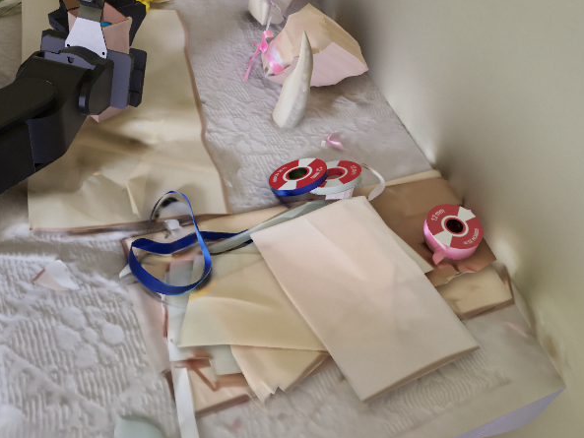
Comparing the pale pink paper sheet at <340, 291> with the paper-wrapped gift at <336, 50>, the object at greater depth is the paper-wrapped gift.
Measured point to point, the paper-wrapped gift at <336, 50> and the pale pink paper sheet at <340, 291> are 47.9 centimetres apart.
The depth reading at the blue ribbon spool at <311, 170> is 104.4 centimetres.
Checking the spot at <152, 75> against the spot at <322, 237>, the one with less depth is the spot at <322, 237>.
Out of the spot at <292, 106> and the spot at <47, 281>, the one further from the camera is the spot at <292, 106>.
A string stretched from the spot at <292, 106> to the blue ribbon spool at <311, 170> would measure 16.4 centimetres.
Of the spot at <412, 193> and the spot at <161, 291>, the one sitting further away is the spot at <412, 193>.
